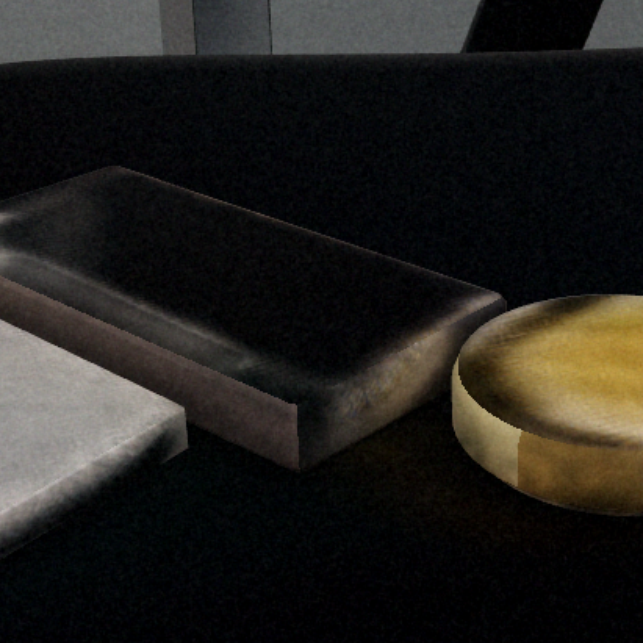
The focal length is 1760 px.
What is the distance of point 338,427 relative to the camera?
430 millimetres

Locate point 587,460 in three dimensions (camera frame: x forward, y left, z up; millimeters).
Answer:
(397, -60, -31)

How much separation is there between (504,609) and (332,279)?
128mm

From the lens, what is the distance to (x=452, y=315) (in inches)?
17.94

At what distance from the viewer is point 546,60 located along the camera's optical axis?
0.696 meters

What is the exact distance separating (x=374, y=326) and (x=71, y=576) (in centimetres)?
10.5

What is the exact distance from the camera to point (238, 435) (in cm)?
43.6

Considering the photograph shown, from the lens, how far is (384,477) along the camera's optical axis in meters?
0.426

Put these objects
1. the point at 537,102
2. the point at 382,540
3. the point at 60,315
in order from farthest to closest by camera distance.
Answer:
the point at 537,102 → the point at 60,315 → the point at 382,540

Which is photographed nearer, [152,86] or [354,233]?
[354,233]

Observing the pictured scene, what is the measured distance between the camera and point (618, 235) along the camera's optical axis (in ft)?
1.787

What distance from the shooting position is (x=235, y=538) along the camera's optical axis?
40.5 centimetres

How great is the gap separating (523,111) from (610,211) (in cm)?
9.6

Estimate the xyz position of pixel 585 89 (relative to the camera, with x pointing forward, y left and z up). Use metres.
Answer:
(0.664, -0.100, 0.088)

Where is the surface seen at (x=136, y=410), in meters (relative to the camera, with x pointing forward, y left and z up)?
(0.435, 0.045, -0.022)

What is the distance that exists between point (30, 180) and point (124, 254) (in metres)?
0.119

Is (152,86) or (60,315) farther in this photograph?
(152,86)

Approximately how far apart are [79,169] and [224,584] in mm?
255

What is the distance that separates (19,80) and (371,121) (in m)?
0.151

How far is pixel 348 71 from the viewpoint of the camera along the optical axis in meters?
0.694

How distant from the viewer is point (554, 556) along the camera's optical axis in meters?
0.394

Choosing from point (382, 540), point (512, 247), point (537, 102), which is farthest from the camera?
point (537, 102)

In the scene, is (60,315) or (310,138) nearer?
(60,315)
